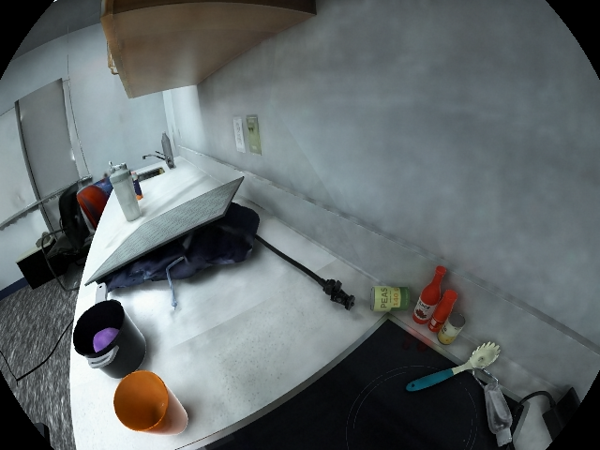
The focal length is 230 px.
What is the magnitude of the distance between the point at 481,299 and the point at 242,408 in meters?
0.355

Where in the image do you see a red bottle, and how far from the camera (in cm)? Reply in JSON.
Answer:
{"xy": [444, 305], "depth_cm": 26.6}

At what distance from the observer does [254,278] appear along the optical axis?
1.450 feet

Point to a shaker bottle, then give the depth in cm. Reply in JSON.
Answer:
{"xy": [119, 182], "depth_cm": 63.5}

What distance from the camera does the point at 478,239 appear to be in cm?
24.2

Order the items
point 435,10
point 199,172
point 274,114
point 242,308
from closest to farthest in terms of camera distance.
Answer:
1. point 435,10
2. point 242,308
3. point 274,114
4. point 199,172

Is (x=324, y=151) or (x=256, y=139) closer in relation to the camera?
(x=324, y=151)

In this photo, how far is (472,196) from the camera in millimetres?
233

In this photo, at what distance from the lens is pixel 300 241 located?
0.548m

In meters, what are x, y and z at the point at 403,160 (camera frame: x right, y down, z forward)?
(0.151, -0.094, 0.302)

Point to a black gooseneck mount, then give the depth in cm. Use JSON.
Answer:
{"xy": [329, 289], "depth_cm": 36.1}

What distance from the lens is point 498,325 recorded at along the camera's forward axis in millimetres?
221

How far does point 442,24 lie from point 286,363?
1.617 ft

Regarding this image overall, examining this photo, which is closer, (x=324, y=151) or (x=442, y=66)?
(x=442, y=66)

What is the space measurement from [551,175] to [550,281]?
13.4 centimetres

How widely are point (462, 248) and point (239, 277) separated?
0.403 meters

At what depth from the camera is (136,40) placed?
23.7cm

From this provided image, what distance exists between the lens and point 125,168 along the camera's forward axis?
654 mm

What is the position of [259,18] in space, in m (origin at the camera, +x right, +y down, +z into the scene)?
(-0.073, -0.372, 0.289)

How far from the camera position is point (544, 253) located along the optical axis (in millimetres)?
163

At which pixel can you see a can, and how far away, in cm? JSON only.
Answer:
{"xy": [395, 294], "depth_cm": 32.7}

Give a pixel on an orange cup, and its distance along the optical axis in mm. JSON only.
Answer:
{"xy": [149, 400], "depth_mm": 191}

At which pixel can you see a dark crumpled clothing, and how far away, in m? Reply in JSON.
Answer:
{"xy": [241, 228], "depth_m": 0.505}
